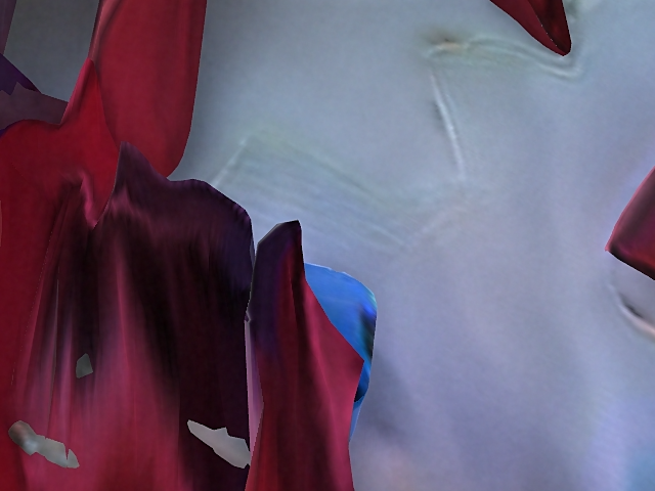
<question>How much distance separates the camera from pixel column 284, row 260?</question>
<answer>11.3 in</answer>
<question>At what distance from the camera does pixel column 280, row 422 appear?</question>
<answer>10.6 in</answer>
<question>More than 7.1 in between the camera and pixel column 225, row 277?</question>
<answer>Yes</answer>
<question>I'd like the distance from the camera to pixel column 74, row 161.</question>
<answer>12.9 in</answer>
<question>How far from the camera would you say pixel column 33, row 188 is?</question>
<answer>12.6 in</answer>
